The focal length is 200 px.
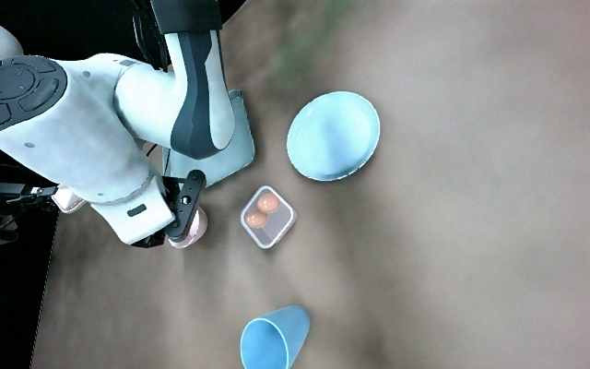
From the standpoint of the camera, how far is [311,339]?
35.2 cm

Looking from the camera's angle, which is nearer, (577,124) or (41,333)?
(577,124)

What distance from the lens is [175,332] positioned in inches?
19.43

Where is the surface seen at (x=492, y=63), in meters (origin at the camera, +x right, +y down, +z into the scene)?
(0.319, -0.196, 0.321)

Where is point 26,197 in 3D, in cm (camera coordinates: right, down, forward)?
(-64.7, 3.2, 47.8)

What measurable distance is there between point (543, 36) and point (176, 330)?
2.988 feet

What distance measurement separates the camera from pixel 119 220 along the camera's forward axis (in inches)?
10.05

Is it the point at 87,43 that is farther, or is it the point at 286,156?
the point at 87,43

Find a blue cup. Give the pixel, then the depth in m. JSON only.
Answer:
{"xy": [270, 344], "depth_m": 0.327}

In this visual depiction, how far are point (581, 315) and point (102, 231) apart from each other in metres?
1.20

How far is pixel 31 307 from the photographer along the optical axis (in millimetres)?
836

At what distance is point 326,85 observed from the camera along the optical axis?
452 millimetres

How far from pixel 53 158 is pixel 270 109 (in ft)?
1.34

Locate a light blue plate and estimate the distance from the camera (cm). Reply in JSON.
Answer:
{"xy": [349, 134], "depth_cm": 39.2}

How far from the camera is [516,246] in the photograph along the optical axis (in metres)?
0.26

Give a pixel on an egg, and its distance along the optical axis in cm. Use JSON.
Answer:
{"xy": [253, 220], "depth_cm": 40.0}

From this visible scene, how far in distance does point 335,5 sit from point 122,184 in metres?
0.60

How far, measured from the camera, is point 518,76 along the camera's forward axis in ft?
0.99

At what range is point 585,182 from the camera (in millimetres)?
250

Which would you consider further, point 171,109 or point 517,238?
point 517,238
